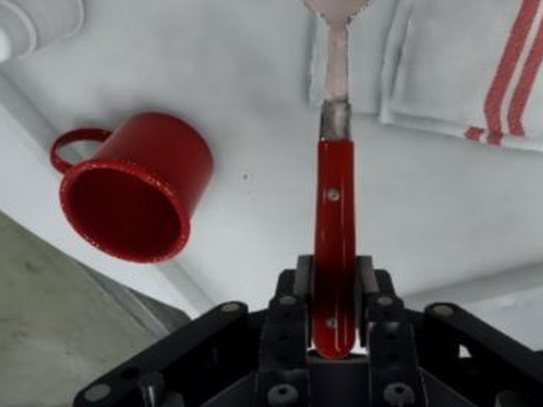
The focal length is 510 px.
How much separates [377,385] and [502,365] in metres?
0.04

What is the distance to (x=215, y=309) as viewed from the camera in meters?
0.17

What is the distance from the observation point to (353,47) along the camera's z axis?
333 mm

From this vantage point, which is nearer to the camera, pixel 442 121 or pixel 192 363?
pixel 192 363

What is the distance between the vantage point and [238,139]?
1.328ft

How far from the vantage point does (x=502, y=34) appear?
0.30 meters

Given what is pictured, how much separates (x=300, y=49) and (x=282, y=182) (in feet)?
0.37

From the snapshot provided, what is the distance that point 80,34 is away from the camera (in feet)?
1.25

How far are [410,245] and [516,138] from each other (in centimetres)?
13.5

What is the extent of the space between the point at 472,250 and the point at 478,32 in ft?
0.63

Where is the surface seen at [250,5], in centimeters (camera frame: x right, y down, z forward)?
(-1.3, -12.9, 33.8)

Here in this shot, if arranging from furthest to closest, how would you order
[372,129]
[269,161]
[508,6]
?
[269,161] > [372,129] > [508,6]

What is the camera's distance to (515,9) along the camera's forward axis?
287 mm

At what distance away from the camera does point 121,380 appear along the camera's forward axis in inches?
5.25

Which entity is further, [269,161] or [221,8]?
[269,161]

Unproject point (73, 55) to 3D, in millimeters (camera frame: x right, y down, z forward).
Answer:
(-142, -108, 393)

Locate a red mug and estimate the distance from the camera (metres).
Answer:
(164, 189), 0.344 metres

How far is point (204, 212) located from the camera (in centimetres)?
46.0
